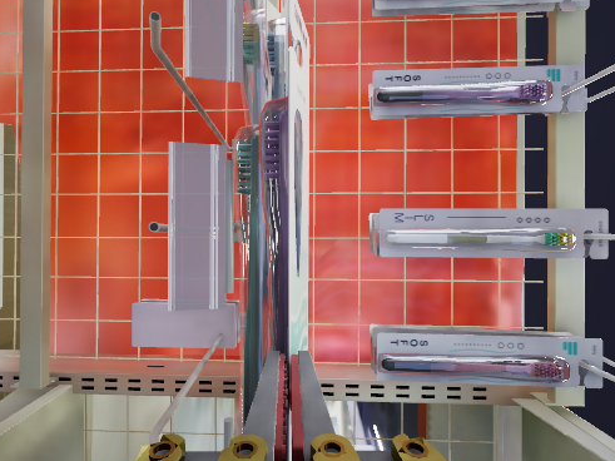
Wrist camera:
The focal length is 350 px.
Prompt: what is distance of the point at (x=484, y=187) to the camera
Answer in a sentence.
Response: The depth is 0.545 metres.

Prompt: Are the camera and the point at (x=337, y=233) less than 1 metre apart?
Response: yes

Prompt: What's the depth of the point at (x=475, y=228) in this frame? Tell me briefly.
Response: Close to 0.383 metres.

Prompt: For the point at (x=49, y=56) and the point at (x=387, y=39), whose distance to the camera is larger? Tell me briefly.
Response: The point at (x=387, y=39), I'd say.

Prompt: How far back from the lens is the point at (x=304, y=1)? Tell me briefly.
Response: Looks like 0.551 metres.

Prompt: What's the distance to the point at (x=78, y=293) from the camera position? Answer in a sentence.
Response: Its depth is about 0.537 metres.

